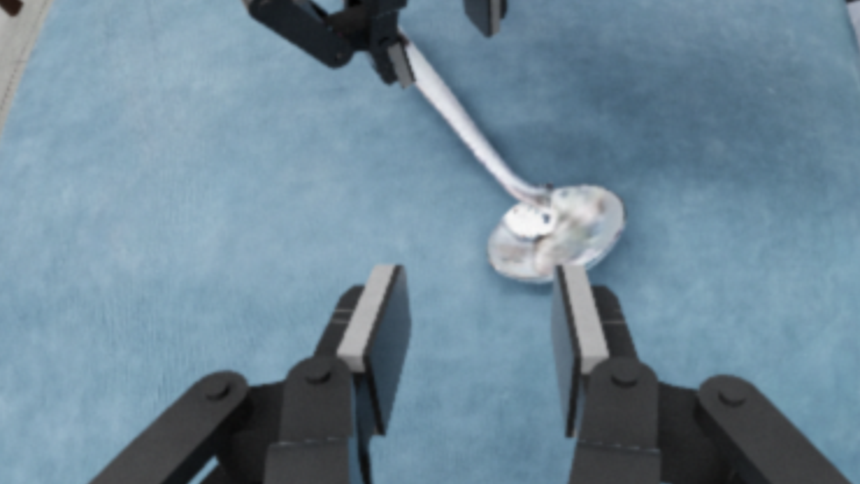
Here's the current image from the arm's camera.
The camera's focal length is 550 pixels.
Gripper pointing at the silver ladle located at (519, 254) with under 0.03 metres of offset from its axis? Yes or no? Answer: no
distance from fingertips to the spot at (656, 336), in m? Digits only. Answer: 0.186
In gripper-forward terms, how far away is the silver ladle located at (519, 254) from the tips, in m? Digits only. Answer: 0.150
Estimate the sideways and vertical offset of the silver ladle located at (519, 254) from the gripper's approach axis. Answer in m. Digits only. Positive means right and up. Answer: [0.014, -0.067]
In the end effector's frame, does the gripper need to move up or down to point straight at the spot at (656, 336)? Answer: down
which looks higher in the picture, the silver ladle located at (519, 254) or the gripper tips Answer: the silver ladle located at (519, 254)
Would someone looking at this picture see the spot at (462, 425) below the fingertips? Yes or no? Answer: yes
